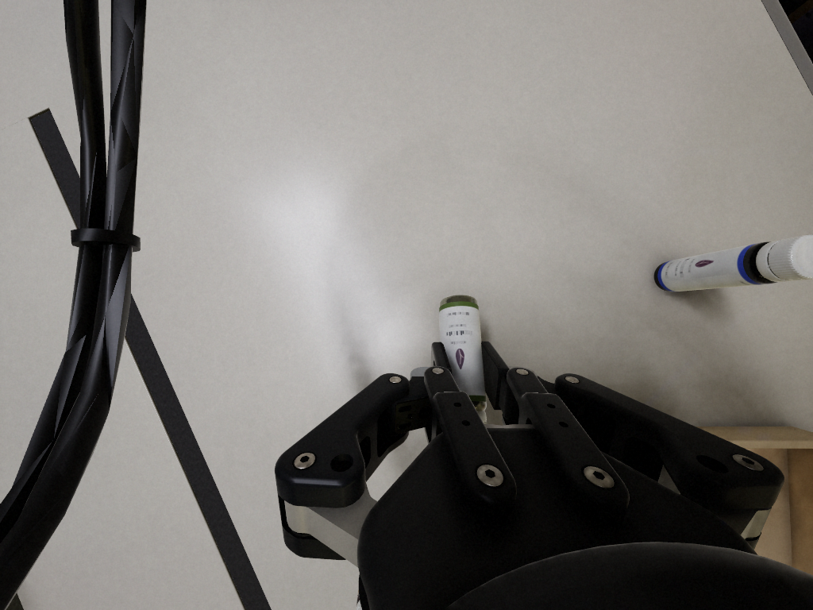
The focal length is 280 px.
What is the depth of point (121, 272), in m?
0.078
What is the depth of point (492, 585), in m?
0.034
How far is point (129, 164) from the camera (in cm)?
7.7
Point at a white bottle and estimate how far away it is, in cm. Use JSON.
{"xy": [718, 268], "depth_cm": 17.1}
